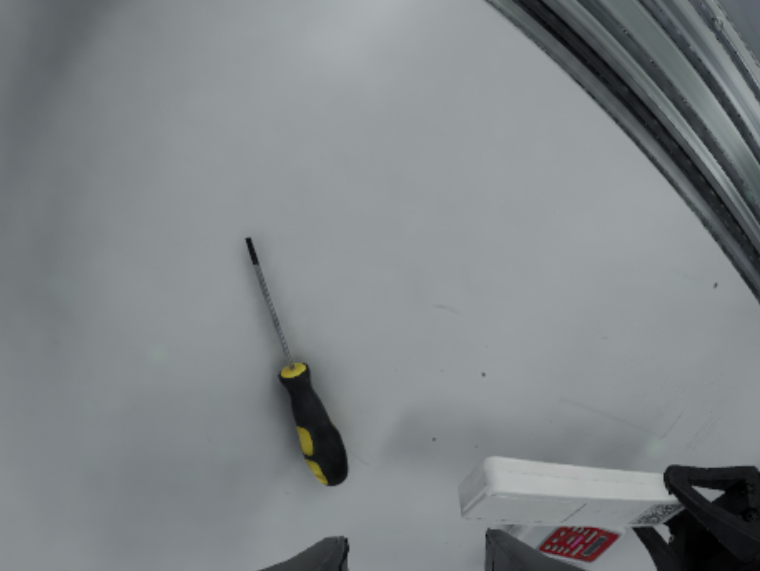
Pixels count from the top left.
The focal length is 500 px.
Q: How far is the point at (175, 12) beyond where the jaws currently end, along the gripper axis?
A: In the gripper's forward direction, the gap from the tips to the point at (175, 12) measures 72 millimeters.
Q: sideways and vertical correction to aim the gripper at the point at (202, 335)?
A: The sideways and vertical offset from the gripper's axis to the point at (202, 335) is 115 millimeters left and 44 millimeters up.
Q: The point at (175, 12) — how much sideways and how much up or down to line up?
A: Getting the TCP in line with the point at (175, 12) takes 110 millimeters left and 200 millimeters up.
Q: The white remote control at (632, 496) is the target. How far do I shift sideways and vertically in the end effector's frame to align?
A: The sideways and vertical offset from the gripper's axis to the white remote control at (632, 496) is 116 millimeters right and 40 millimeters down.
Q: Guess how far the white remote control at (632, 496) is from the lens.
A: The camera sees the white remote control at (632, 496) at a depth of 239 millimeters.
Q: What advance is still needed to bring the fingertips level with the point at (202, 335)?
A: Measured along the approach axis, the fingertips are short of the point at (202, 335) by 125 millimeters.
